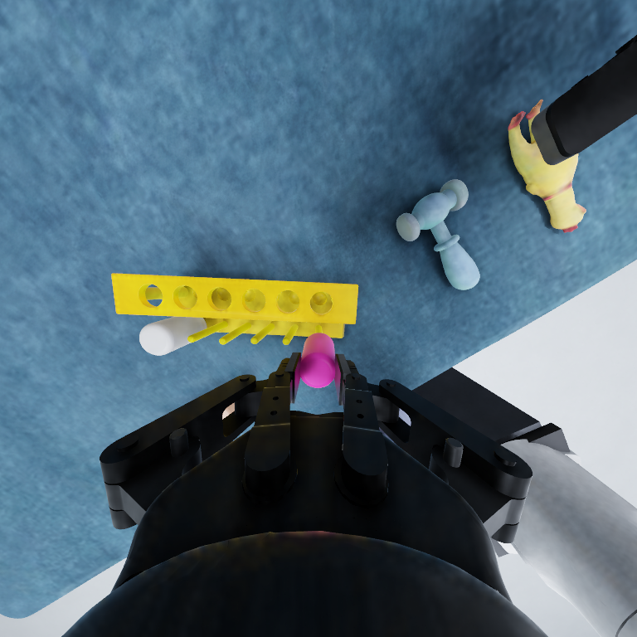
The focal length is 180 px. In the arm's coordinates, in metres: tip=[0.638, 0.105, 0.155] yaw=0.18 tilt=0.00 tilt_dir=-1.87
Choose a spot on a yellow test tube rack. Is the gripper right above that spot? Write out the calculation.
Yellow test tube rack: at (299, 318)
Where the gripper would land: (318, 332)
Gap right in the picture ~ -0.019 m
Gap up in the picture ~ 0.033 m
Picture right, in the arm's axes = (cos(yaw), sin(yaw)) = (cos(0.18), sin(0.18)) = (0.984, 0.179)
Picture up, in the arm's axes = (-sin(yaw), cos(yaw)) = (-0.179, 0.984)
Move = gap right * picture right + gap up * picture up = -0.019 * (0.984, 0.179) + 0.033 * (-0.179, 0.984) = (-0.025, 0.029) m
New position = tip + move = (0.638, 0.105) + (-0.025, 0.029) = (0.613, 0.134) m
Distance to move = sqrt((-0.025)**2 + 0.029**2) = 0.038 m
Lined up (within 0.02 m)? 0.038 >= 0.02, so no
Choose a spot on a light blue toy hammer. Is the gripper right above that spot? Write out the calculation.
Light blue toy hammer: at (433, 215)
Where the gripper would land: (318, 332)
Gap right in the picture ~ 0.125 m
Gap up in the picture ~ 0.147 m
Picture right, in the arm's axes = (cos(yaw), sin(yaw)) = (cos(0.18), sin(0.18)) = (0.984, 0.179)
Picture up, in the arm's axes = (-sin(yaw), cos(yaw)) = (-0.179, 0.984)
Move = gap right * picture right + gap up * picture up = 0.125 * (0.984, 0.179) + 0.147 * (-0.179, 0.984) = (0.097, 0.167) m
New position = tip + move = (0.638, 0.105) + (0.097, 0.167) = (0.735, 0.272) m
Distance to move = sqrt(0.097**2 + 0.167**2) = 0.193 m
Lined up (within 0.02 m)? 0.193 >= 0.02, so no
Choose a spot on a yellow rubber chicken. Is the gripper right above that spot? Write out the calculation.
Yellow rubber chicken: at (524, 158)
Where the gripper would land: (318, 332)
Gap right in the picture ~ 0.233 m
Gap up in the picture ~ 0.219 m
Picture right, in the arm's axes = (cos(yaw), sin(yaw)) = (cos(0.18), sin(0.18)) = (0.984, 0.179)
Picture up, in the arm's axes = (-sin(yaw), cos(yaw)) = (-0.179, 0.984)
Move = gap right * picture right + gap up * picture up = 0.233 * (0.984, 0.179) + 0.219 * (-0.179, 0.984) = (0.190, 0.257) m
New position = tip + move = (0.638, 0.105) + (0.190, 0.257) = (0.828, 0.362) m
Distance to move = sqrt(0.190**2 + 0.257**2) = 0.320 m
Lined up (within 0.02 m)? 0.320 >= 0.02, so no
